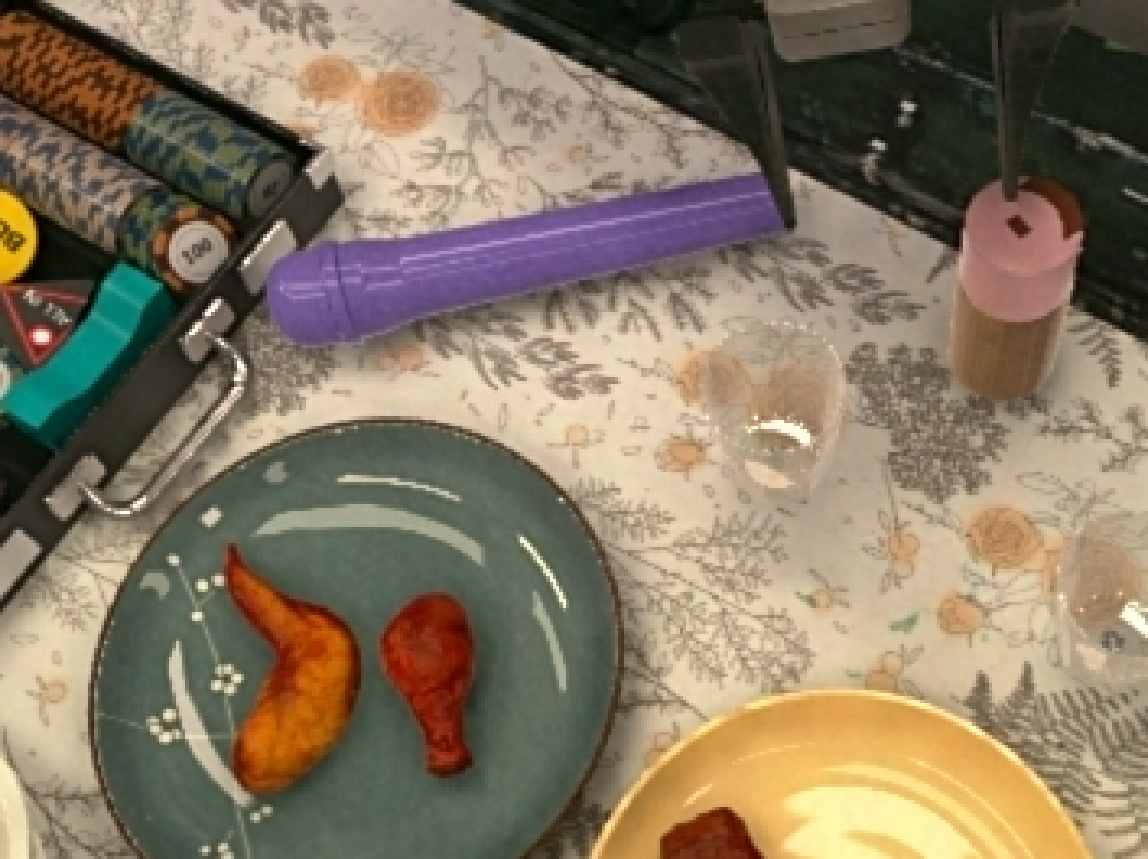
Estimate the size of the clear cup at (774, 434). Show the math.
True size ≈ 8.0 cm
Edges: (774, 322), (774, 504)
Size in the image = 504 - 322 = 182 px
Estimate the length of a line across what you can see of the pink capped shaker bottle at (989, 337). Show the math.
True size ≈ 4.6 cm
Edges: (950, 328), (1056, 353)
Size in the image = √((1056 - 950)² + (353 - 328)²) = 109 px
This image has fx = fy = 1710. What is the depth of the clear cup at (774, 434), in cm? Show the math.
Distance from the camera = focal length × true size / size in the image = 1710 × 8.0 / 182 = 75.2 cm
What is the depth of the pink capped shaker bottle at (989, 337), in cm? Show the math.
Distance from the camera = focal length × true size / size in the image = 1710 × 4.6 / 109 = 72.2 cm
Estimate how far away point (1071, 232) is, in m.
0.665
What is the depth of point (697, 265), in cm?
79.7
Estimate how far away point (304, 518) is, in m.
0.731
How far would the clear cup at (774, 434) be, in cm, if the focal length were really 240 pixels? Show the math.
Distance from the camera = focal length × true size / size in the image = 240 × 8.0 / 182 = 10.5 cm
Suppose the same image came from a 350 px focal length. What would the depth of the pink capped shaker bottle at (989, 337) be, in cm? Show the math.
Distance from the camera = focal length × true size / size in the image = 350 × 4.6 / 109 = 14.8 cm
